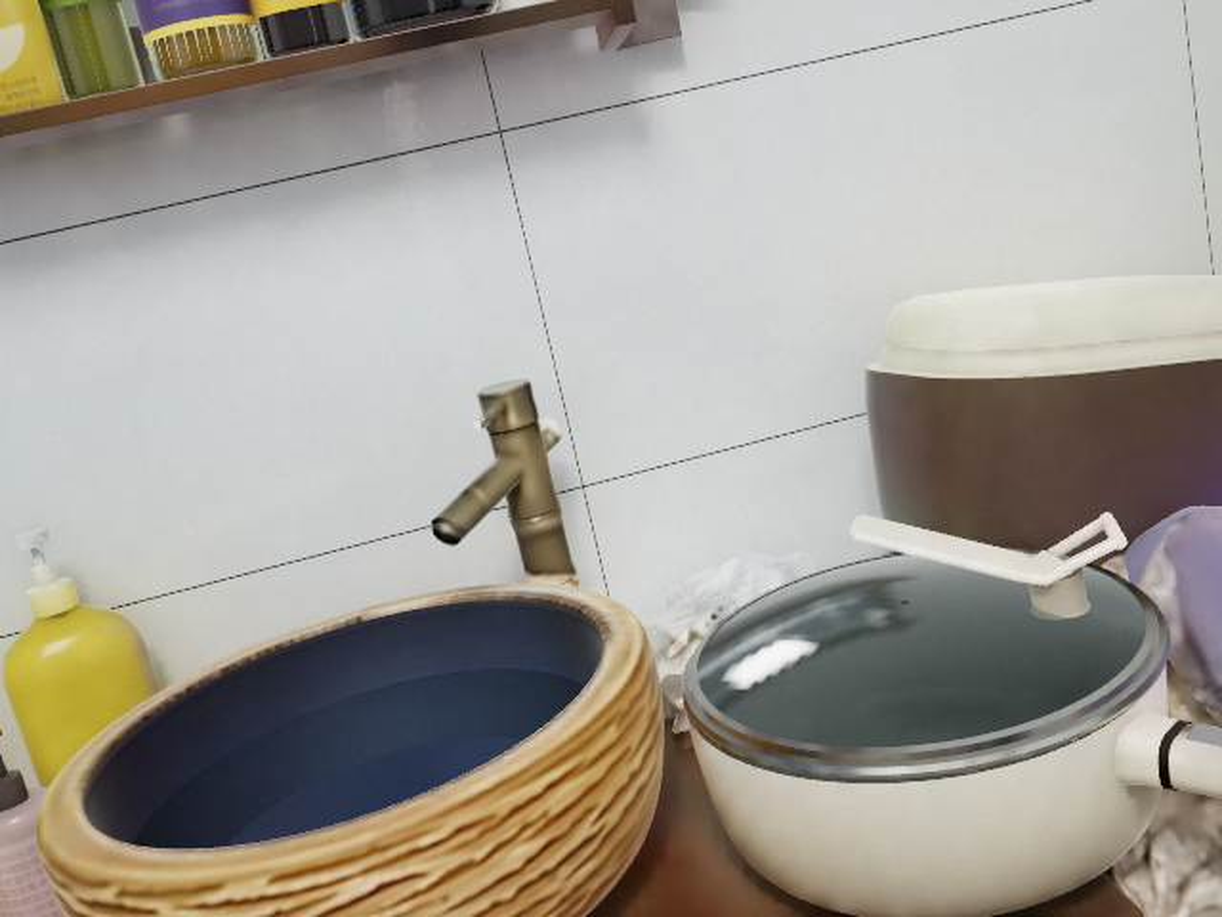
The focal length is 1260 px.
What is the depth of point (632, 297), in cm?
107.2
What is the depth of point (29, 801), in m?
0.922
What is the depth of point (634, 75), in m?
1.036
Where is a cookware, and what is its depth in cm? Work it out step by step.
Position in the image: (850, 637)
Edges: (695, 650), (1170, 643)
Apparent size = √((1170 - 695)² + (650 - 643)²) = 475 px
Physical size ≈ 28.6 cm
Distance = focal length · physical size / apparent size = 1260 · 28.6 / 475 = 75.9 cm
